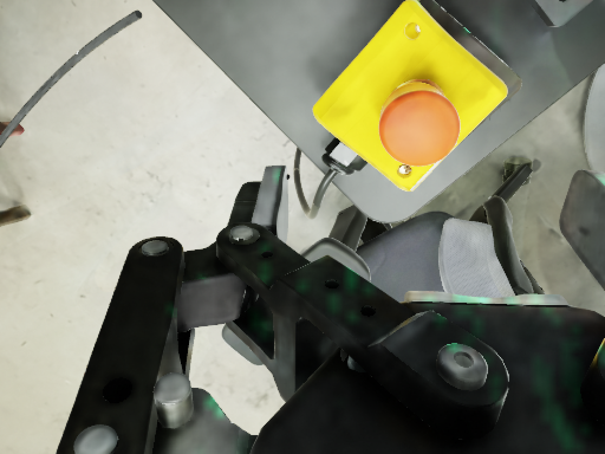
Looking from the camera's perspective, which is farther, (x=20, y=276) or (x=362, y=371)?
(x=20, y=276)

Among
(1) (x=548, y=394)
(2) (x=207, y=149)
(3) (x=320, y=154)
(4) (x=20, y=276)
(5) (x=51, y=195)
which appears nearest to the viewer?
(1) (x=548, y=394)

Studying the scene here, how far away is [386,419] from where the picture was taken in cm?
7.4

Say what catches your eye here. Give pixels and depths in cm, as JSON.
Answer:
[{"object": "emergency stop button", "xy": [421, 128], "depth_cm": 23.2}]

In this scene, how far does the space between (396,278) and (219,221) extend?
58.5 centimetres

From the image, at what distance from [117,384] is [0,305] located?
5.247 ft

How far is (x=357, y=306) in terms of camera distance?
0.086 m

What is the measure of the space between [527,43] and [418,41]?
0.298ft

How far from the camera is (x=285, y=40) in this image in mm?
318

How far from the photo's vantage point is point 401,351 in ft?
0.242

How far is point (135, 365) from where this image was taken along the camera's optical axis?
0.081m

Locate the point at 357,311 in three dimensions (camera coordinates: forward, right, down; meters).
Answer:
(0.085, 0.009, 0.014)

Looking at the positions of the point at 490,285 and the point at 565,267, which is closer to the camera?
the point at 490,285

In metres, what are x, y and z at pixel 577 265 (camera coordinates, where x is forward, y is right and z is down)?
(1.243, 0.673, 0.094)

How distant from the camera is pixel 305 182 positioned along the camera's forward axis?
121.7 cm

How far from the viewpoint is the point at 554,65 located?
1.019ft

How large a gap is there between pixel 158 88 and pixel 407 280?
720 mm

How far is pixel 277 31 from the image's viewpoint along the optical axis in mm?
316
